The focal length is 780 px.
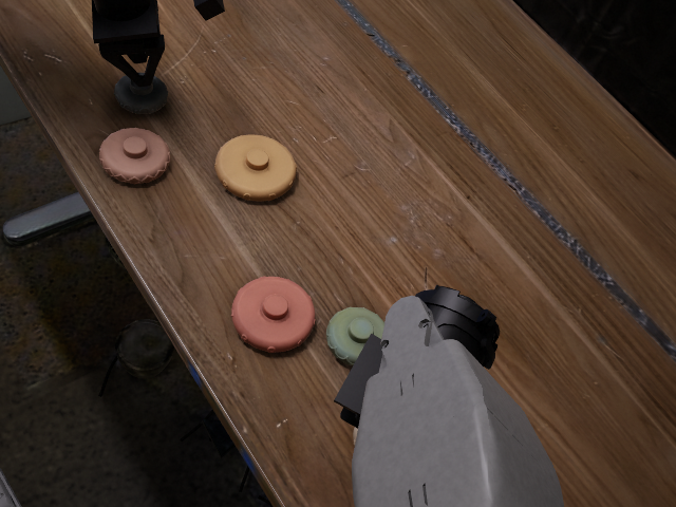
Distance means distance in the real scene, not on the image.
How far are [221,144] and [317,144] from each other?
0.117m

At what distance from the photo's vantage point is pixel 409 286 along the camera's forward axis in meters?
0.866

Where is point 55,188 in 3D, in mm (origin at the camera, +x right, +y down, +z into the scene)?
(-680, -156, 1895)

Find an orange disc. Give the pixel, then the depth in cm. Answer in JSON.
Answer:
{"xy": [276, 168], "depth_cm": 90.1}

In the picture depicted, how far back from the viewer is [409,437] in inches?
16.79

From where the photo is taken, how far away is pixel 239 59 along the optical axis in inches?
40.04

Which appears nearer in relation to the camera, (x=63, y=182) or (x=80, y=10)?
(x=80, y=10)

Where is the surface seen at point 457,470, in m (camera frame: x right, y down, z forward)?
(0.060, 0.110, 0.392)

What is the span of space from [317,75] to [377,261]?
297 millimetres

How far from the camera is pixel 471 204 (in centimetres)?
95.5

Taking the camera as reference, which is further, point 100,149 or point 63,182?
point 63,182

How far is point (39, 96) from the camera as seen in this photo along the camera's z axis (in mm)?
914

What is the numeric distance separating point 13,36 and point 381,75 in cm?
46.5

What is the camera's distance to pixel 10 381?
1.605 metres

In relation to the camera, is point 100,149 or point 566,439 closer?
point 566,439

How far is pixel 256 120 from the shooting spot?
0.962 metres

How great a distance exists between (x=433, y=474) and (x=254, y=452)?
355 mm

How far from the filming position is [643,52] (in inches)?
41.90

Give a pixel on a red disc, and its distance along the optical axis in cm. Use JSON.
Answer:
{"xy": [260, 301], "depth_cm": 79.6}

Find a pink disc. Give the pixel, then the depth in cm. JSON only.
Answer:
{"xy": [145, 152], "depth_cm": 87.1}
